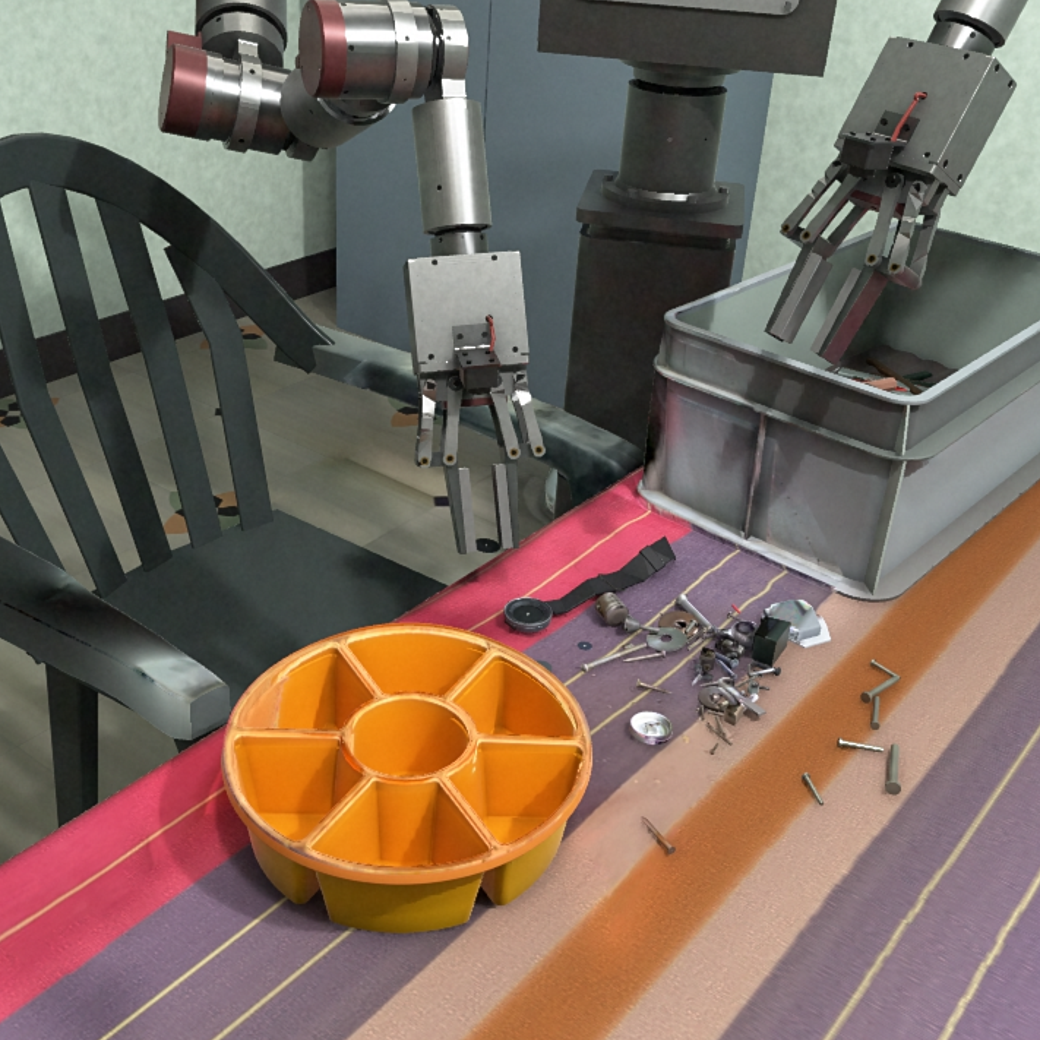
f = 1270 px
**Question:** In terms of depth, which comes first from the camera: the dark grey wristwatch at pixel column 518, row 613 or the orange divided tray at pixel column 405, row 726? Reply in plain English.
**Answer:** The orange divided tray, I think.

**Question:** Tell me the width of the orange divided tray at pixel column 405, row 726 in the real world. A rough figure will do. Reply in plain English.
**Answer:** About 0.21 m.

